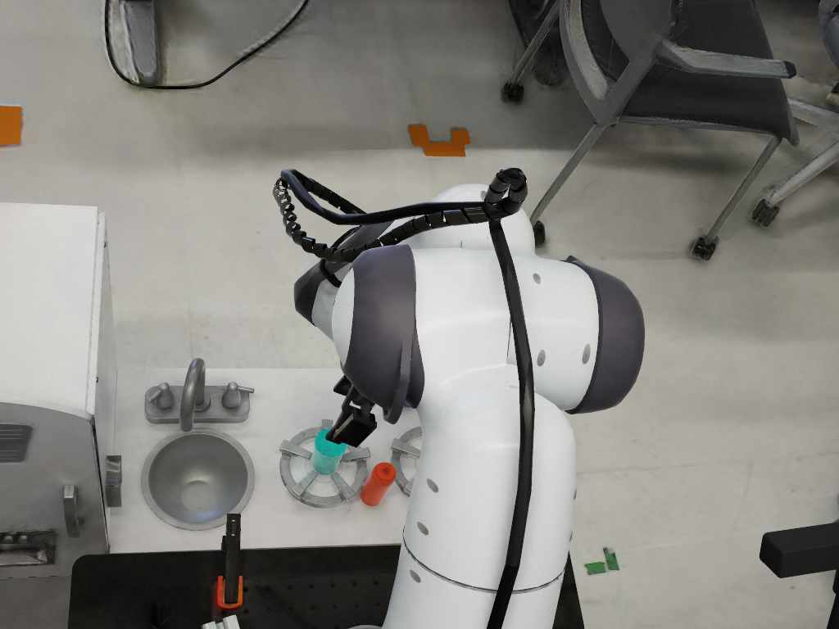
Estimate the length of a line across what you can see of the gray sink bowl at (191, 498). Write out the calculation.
Actual span ≈ 16.4 cm
Opposite edges: (140, 479), (254, 479)
Span in pixels = 254 − 140 = 114 px
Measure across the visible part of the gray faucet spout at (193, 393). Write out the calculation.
Actual span ≈ 10.5 cm
Opposite edges: (187, 431), (199, 358)
Span in pixels = √((199 − 187)² + (431 − 358)²) = 74 px
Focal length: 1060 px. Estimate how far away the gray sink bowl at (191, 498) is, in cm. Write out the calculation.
Distance = focal length × actual span / span in pixels = 1060 × 16.4 / 114 = 152.5 cm
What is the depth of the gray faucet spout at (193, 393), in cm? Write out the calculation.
Distance = focal length × actual span / span in pixels = 1060 × 10.5 / 74 = 150.4 cm
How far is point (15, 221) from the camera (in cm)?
129.5
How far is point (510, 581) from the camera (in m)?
0.640
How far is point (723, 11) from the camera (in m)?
2.447
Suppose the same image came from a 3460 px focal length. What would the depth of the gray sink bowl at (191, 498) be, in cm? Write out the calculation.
Distance = focal length × actual span / span in pixels = 3460 × 16.4 / 114 = 497.8 cm
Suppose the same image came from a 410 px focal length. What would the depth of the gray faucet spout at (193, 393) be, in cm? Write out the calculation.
Distance = focal length × actual span / span in pixels = 410 × 10.5 / 74 = 58.2 cm
